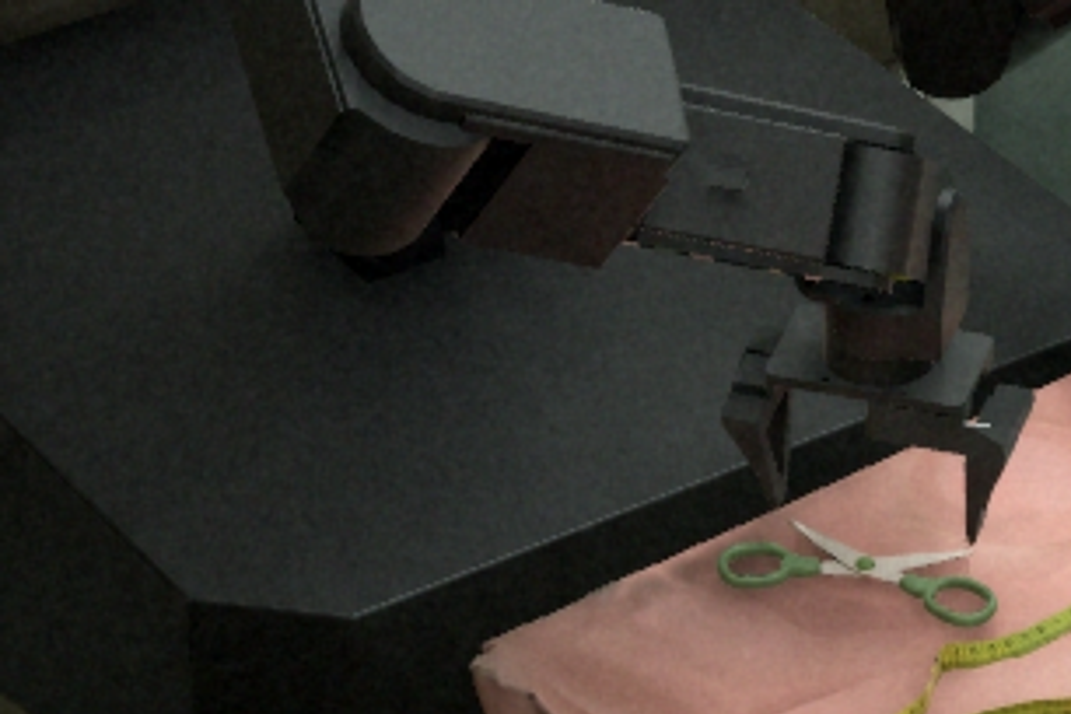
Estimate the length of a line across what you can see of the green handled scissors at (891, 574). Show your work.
Real span ~ 13.8 cm
Edges: (728, 546), (993, 593)
Apparent span = sqrt((993 - 728)**2 + (593 - 546)**2) = 269 px
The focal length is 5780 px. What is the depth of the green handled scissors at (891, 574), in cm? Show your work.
Depth = focal length * real span / apparent span = 5780 * 13.8 / 269 = 296.5 cm
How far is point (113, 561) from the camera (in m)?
3.04
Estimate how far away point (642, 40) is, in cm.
265.2
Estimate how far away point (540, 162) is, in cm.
261.1
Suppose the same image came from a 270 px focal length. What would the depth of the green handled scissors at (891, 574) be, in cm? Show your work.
Depth = focal length * real span / apparent span = 270 * 13.8 / 269 = 13.9 cm
